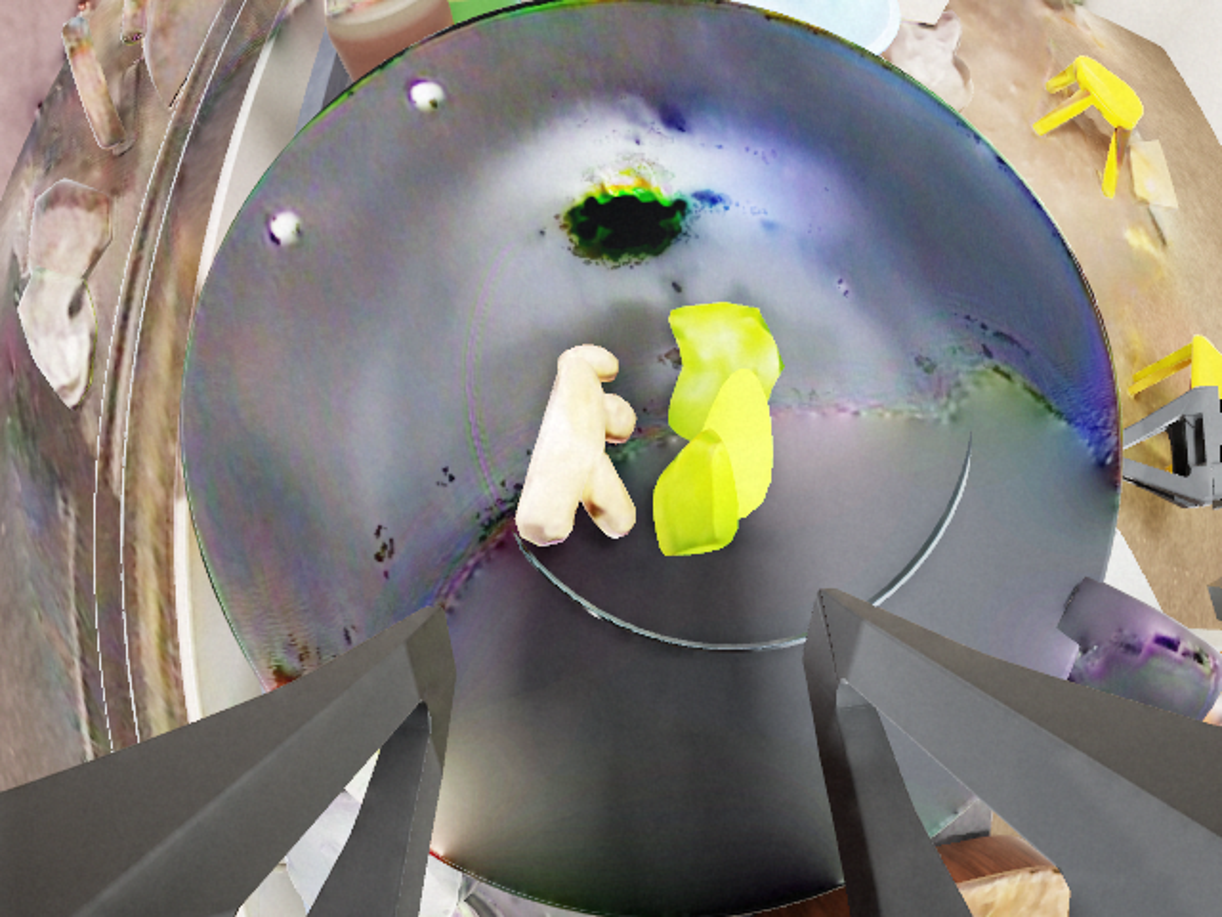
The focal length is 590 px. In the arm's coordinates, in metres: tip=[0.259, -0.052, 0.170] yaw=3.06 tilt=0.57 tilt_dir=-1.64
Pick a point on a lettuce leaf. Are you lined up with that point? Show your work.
Lettuce leaf: at (703, 337)
Spot straight below the gripper: (620, 587)
Offset right in the picture ≈ 0.040 m
Offset up in the picture ≈ 0.115 m
Picture right, in the arm's axes = (cos(yaw), sin(yaw)) = (cos(3.06), sin(3.06)) = (-0.997, 0.082)
Picture up, in the arm's axes = (-sin(yaw), cos(yaw)) = (-0.082, -0.997)
Move = offset right · picture right + offset up · picture up = 0.040 · (-0.997, 0.082) + 0.115 · (-0.082, -0.997) = (-0.049, -0.111) m
Goal = tip + move = (0.259, -0.052) + (-0.049, -0.111) = (0.210, -0.163) m
Length of the move = √((-0.049)² + (-0.111)²) = 0.121 m
Lined up (within 0.02 m)? 0.121 ≥ 0.02, so no
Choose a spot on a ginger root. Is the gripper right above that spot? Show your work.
Ginger root: at (564, 436)
Spot straight below the gripper: (620, 587)
Offset right in the picture ≈ -0.023 m
Offset up in the picture ≈ 0.060 m
Picture right, in the arm's axes = (cos(yaw), sin(yaw)) = (cos(3.06), sin(3.06)) = (-0.997, 0.082)
Picture up, in the arm's axes = (-sin(yaw), cos(yaw)) = (-0.082, -0.997)
Move = offset right · picture right + offset up · picture up = -0.023 · (-0.997, 0.082) + 0.060 · (-0.082, -0.997) = (0.018, -0.062) m
Goal = tip + move = (0.259, -0.052) + (0.018, -0.062) = (0.277, -0.114) m
Length of the move = √(0.018² + (-0.062)²) = 0.065 m
Lined up (within 0.02 m)? 0.065 ≥ 0.02, so no
